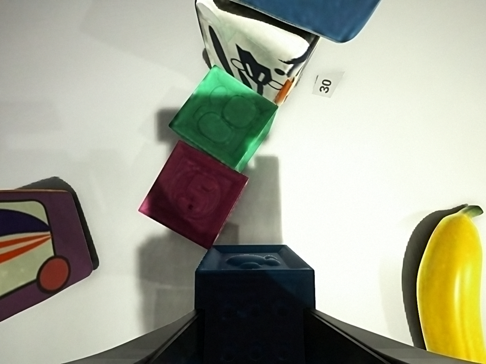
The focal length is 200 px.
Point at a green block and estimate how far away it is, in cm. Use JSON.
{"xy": [239, 123], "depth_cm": 13.7}
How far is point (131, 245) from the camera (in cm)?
18.1
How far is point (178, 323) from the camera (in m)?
0.066
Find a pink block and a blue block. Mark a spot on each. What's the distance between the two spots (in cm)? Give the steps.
Pink block: at (176, 202), depth ≈ 13.4 cm
Blue block: at (256, 321), depth ≈ 9.1 cm
Offset across the image ≈ 7.1 cm
Depth offset = 13.4 − 9.1 = 4.3 cm
Distance = √(offset across the image² + depth offset²) = √(7.1² + 4.3²) = 8.3 cm
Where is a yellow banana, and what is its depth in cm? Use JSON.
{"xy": [440, 281], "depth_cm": 14.9}
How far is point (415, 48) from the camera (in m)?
0.197
